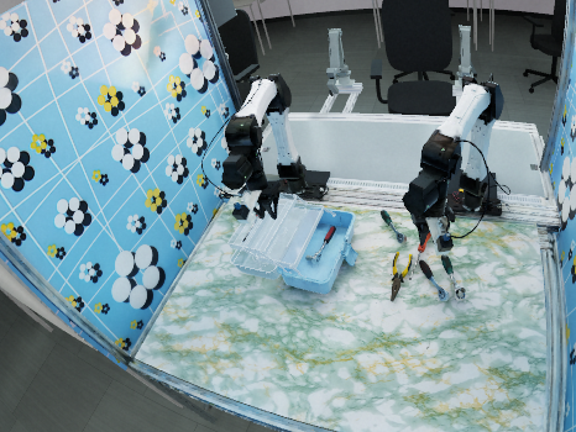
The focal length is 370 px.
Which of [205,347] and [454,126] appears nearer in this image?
[454,126]

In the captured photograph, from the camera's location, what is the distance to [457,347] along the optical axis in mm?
793

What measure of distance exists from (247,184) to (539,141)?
47.04 inches

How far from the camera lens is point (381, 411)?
73.4cm

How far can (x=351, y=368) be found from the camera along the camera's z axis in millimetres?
828

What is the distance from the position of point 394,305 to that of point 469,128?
484 millimetres

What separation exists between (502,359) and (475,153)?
21.39 inches

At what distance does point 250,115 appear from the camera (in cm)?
87.3

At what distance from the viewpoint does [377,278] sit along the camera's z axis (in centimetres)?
99.6

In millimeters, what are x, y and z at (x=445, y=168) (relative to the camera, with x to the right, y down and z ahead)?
(330, -97, 711)

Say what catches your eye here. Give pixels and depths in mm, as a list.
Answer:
- light blue tool box (304, 236): 1065 mm

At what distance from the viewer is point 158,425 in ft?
4.951

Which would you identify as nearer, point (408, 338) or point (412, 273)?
point (408, 338)

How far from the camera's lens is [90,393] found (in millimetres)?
1680

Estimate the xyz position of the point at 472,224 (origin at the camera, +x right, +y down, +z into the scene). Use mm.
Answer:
(577, 28, 1042)

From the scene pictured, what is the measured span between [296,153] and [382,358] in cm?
69.0

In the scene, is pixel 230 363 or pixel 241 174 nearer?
pixel 241 174

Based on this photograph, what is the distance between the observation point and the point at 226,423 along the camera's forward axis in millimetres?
1475
